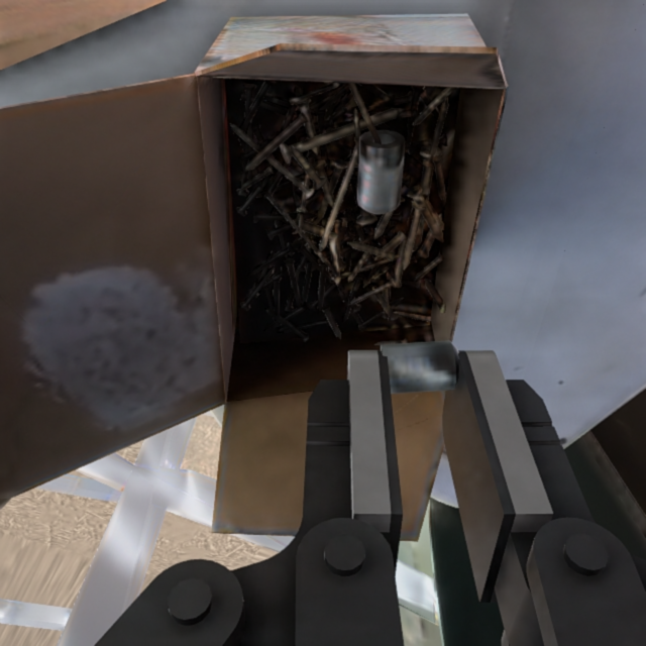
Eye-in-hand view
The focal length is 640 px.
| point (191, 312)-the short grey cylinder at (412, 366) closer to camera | the short grey cylinder at (412, 366) |
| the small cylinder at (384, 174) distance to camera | 14.4 cm |
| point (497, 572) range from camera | 9.4 cm |
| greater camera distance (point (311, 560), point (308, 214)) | point (308, 214) |
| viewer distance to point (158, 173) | 12.6 cm |
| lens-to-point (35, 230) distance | 11.5 cm |
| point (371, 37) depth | 14.3 cm |
